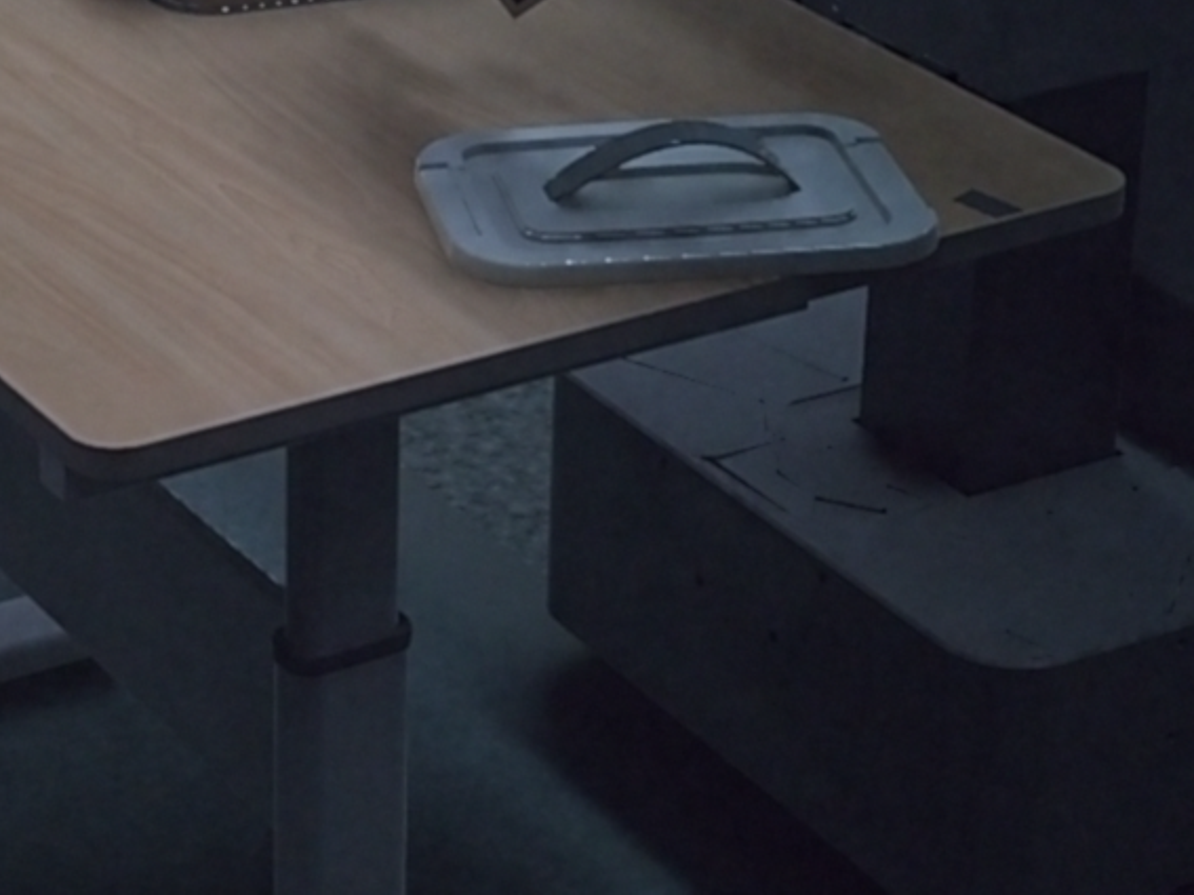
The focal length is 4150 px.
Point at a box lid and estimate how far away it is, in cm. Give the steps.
Pixel: (632, 192)
Edges: (429, 214), (911, 187)
Apparent span = √((911 - 429)² + (214 - 187)²) = 483 px
Actual span ≈ 24.2 cm
Depth = focal length · actual span / apparent span = 4150 · 24.2 / 483 = 207.9 cm
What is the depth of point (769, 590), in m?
2.539
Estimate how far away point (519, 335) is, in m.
1.940
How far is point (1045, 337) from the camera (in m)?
2.528
